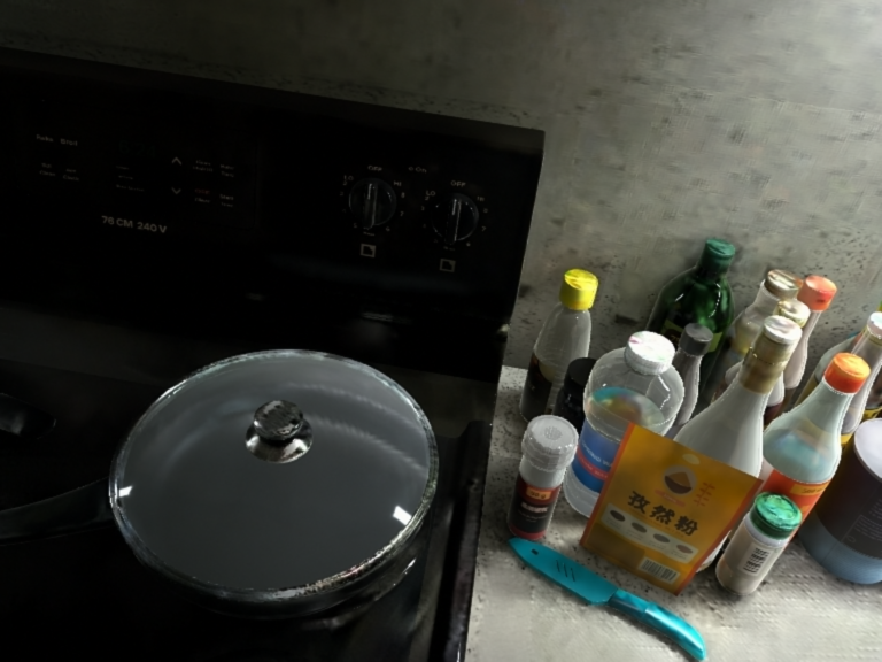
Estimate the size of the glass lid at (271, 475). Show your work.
Actual span ≈ 26.8 cm
Endpoints: (110, 502), (437, 448)
Apparent span = sqrt((437 - 110)^2 + (502 - 448)^2) = 331 px
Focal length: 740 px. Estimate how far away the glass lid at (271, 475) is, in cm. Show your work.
Depth = focal length * actual span / apparent span = 740 * 26.8 / 331 = 59.9 cm
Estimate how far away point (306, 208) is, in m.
0.708
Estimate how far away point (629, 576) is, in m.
0.726
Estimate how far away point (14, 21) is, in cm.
74.4
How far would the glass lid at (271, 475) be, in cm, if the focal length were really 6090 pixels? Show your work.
Depth = focal length * actual span / apparent span = 6090 * 26.8 / 331 = 493.1 cm
